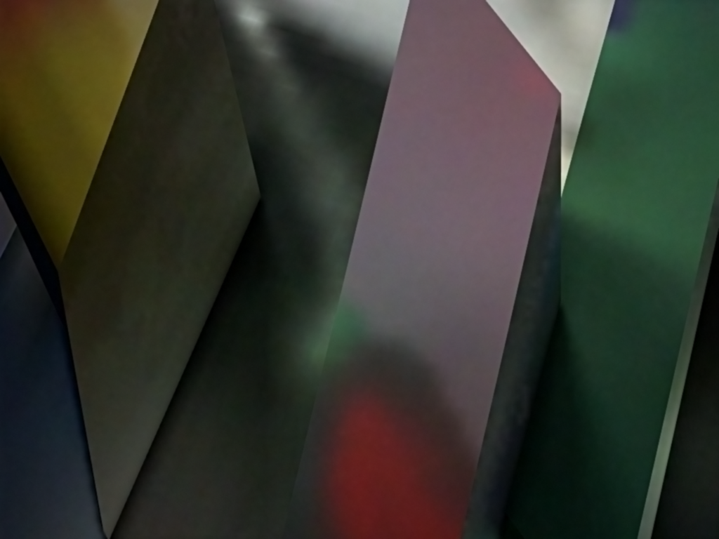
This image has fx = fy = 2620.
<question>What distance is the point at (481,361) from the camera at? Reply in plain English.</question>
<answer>436 millimeters, roughly.</answer>
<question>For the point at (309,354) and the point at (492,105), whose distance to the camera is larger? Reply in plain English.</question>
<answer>The more distant is the point at (309,354).</answer>
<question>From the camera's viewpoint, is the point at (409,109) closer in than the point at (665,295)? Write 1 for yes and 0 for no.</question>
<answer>1</answer>
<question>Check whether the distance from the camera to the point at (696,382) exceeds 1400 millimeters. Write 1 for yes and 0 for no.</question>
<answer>0</answer>
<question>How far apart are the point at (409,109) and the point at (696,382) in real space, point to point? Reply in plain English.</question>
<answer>About 155 millimeters.</answer>
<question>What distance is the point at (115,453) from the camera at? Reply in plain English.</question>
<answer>Somewhere near 558 millimeters.</answer>
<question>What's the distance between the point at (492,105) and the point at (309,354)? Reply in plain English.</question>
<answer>155 millimeters or so.</answer>
